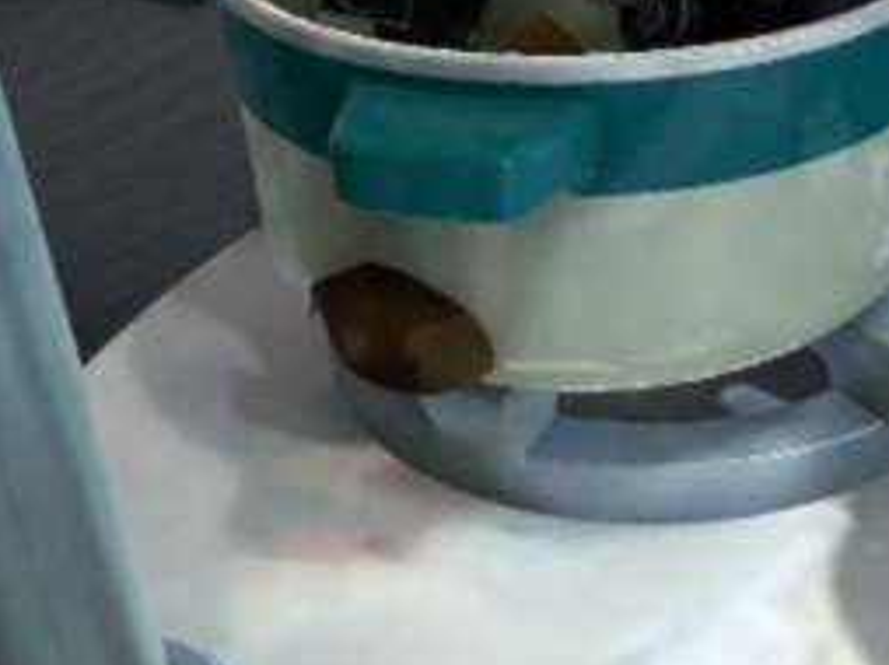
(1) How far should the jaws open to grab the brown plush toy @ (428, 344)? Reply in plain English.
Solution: Probably around 1.8 cm.
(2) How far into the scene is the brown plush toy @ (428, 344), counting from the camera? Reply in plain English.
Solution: Maybe 24.9 cm.
